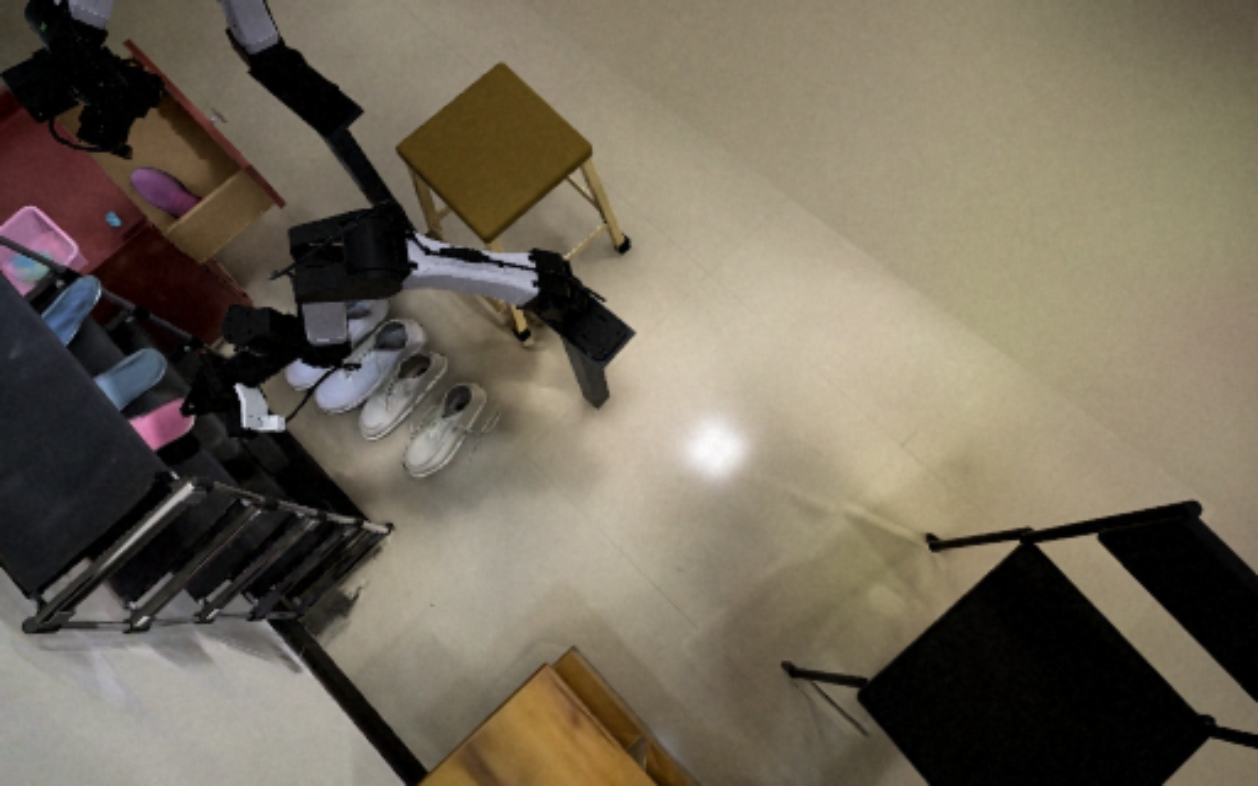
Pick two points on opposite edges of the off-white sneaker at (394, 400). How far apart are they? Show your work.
Actual span ≈ 24.0 cm
Opposite edges: (363, 435), (437, 354)
Span in the image = √((437 − 363)² + (435 − 354)²) = 110 px
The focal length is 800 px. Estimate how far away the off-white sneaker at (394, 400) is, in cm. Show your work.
Distance = focal length × actual span / span in the image = 800 × 24.0 / 110 = 174.5 cm
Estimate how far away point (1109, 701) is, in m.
1.171
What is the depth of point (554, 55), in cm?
204.9
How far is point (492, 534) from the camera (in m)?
1.737
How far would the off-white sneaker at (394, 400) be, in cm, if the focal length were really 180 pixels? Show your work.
Distance = focal length × actual span / span in the image = 180 × 24.0 / 110 = 39.3 cm
